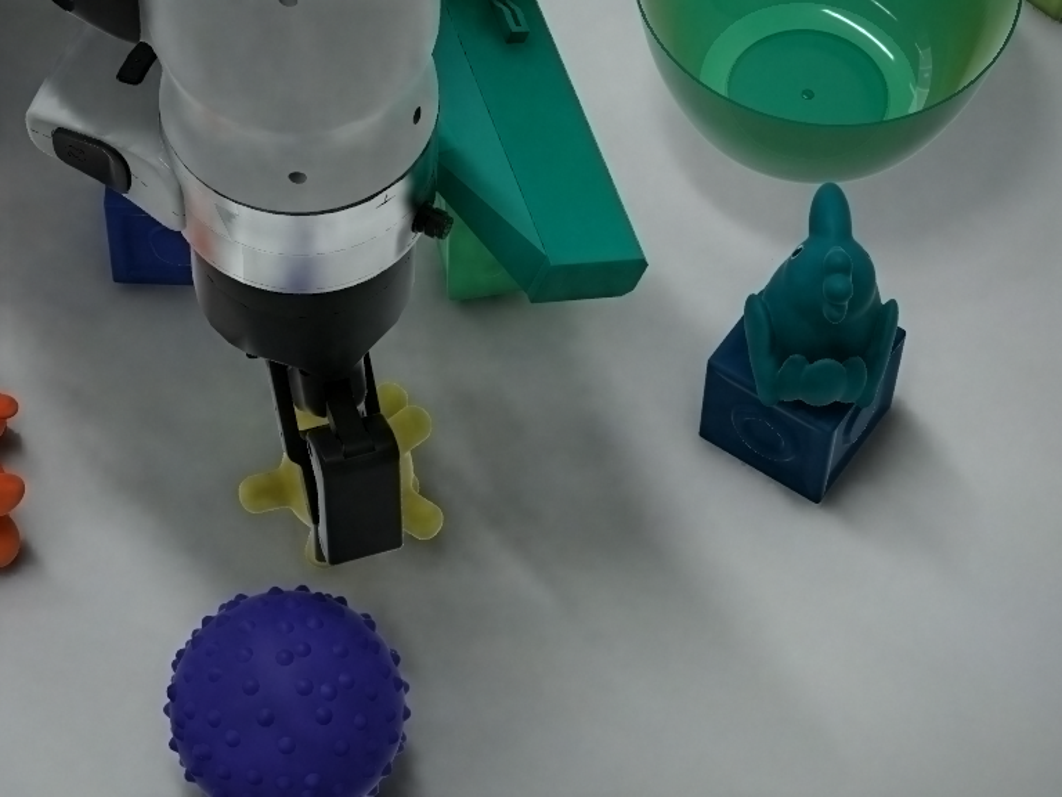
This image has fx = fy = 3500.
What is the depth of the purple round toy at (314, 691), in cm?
121.0
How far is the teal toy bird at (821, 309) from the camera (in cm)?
126.7
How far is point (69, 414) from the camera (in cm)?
133.1
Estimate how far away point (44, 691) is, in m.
1.270
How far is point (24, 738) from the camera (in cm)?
126.0
